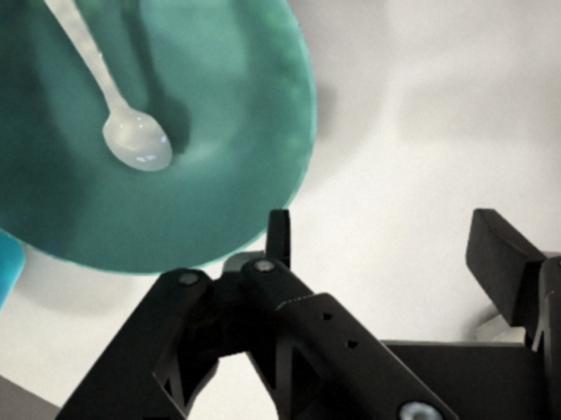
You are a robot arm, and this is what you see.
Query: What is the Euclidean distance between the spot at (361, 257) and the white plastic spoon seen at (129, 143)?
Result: 6.5 in or so.
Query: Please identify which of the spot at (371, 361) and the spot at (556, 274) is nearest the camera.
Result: Should be the spot at (371, 361).
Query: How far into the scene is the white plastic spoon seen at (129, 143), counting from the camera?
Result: Its depth is about 9.1 in.
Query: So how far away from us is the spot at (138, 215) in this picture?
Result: Maybe 10.1 in.
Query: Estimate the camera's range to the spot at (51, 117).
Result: Roughly 9.8 in.
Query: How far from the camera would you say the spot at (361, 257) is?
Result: The depth is 12.3 in.
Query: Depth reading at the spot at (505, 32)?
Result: Roughly 9.0 in.
